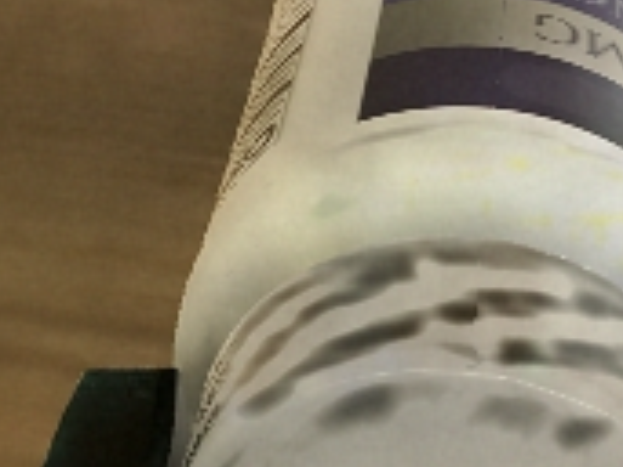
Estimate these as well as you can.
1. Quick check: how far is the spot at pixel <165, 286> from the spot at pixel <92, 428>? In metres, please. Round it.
0.13 metres
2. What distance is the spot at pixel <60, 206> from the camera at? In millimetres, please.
262 millimetres
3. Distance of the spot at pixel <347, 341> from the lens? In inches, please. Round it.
5 inches
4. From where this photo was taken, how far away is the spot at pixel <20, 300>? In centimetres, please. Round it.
27 centimetres
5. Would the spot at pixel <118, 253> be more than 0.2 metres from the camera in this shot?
yes
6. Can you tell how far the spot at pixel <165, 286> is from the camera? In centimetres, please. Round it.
27 centimetres
